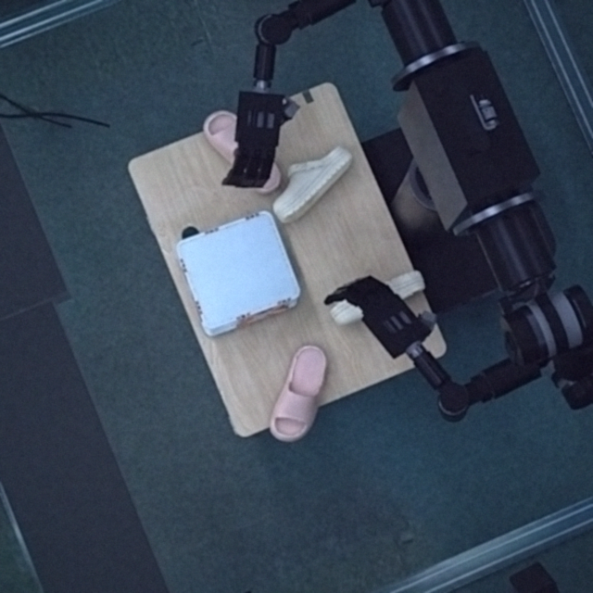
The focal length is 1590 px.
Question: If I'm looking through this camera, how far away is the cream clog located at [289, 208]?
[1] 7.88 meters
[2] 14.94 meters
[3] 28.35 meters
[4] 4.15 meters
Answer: 4

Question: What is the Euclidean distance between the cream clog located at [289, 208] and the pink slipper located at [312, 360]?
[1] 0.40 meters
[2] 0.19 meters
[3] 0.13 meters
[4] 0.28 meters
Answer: 1

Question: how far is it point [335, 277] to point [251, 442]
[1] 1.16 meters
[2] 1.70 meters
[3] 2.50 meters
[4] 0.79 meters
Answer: 4

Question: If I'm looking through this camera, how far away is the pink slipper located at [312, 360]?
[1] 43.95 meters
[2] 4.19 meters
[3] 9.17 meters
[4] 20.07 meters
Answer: 2

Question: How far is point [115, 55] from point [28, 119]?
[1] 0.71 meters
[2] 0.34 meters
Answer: 2

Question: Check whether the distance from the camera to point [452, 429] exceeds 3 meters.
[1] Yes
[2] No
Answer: 1

